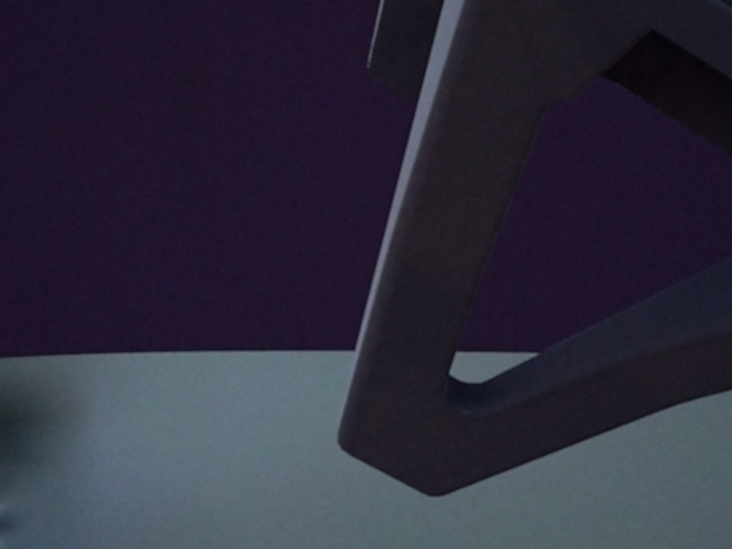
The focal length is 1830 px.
Operator: Out of the point at 611,42 and the point at 403,237, which one is the farther away?
Robot: The point at 403,237 is more distant.
Operator: Is the point at 533,18 nearer than 10 cm to the camera or not?
Robot: no
Operator: distance from camera to the point at 448,11? Roughly is fine.
Robot: The camera is 17 cm from the point at 448,11.
Operator: Distance of the point at 453,287 from the lens? Roughly is fine.
Robot: Depth: 19 cm.
